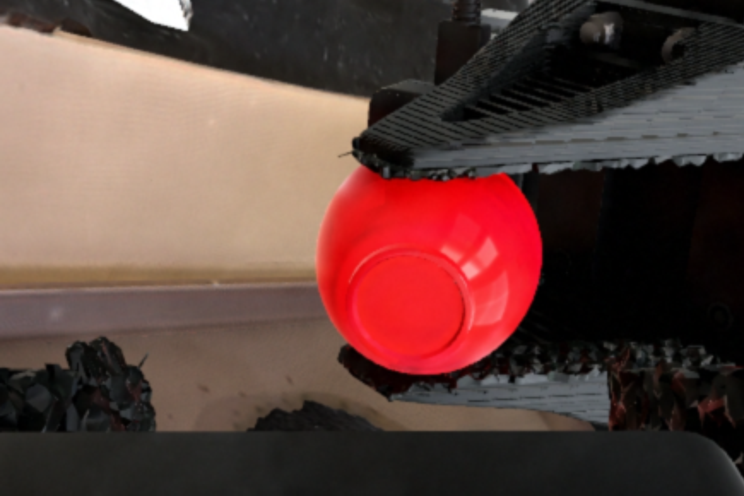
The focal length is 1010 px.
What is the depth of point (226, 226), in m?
0.460
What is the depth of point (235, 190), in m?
0.452
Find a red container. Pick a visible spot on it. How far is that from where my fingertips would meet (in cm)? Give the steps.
Where the fingertips would meet: at (378, 421), depth ≈ 12.0 cm
Red container: at (414, 250), depth ≈ 15.9 cm
Forward = object depth - fingertip depth = 15.9 - 12.0 = 3.9 cm
Right of the fingertips ≈ 0.3 cm
Down from the fingertips ≈ -1.9 cm
Total distance = sqrt(forward^2 + right^2 + down^2) = sqrt(3.9^2 + 0.3^2 + (-1.9)^2) = 4.3 cm
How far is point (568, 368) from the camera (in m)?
0.191
